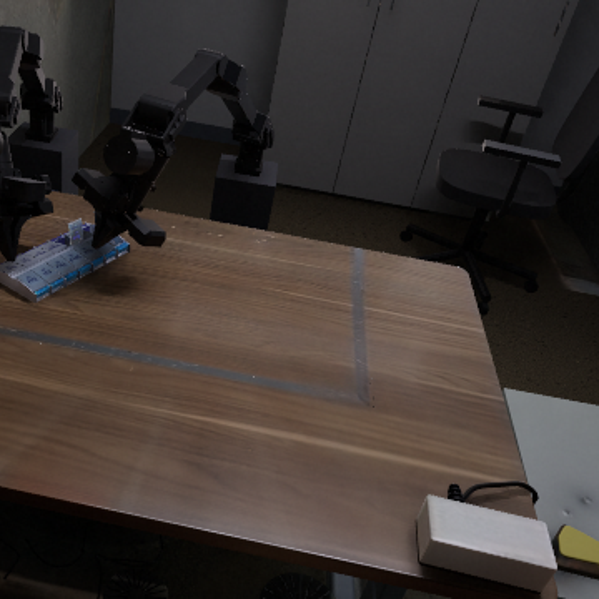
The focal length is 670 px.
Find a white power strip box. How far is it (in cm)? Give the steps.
Pixel: (445, 526)
Edges: (477, 578), (494, 511)
Apparent span = sqrt((494 - 477)^2 + (578 - 511)^2) = 69 px
Physical span: about 7.7 cm
Depth = focal length * physical span / apparent span = 670 * 7.7 / 69 = 74.8 cm
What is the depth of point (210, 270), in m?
1.21
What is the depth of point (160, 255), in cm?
123.3
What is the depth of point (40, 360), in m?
0.96
